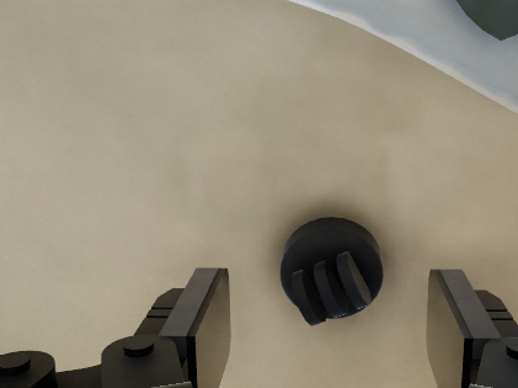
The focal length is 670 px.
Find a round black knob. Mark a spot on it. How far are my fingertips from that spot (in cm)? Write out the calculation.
Where the fingertips would meet: pixel (328, 315), depth: about 15.2 cm
Round black knob: pixel (329, 250), depth: about 16.8 cm
Ahead = object depth - fingertip depth = 16.8 - 15.2 = 1.6 cm
Right of the fingertips: about 0.1 cm
Down from the fingertips: about -1.3 cm
Straight-line distance = sqrt(ahead^2 + right^2 + down^2) = sqrt(1.6^2 + 0.1^2 + (-1.3)^2) = 2.1 cm
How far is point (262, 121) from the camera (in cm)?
16.5
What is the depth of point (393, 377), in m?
0.199
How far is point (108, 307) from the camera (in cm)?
19.1
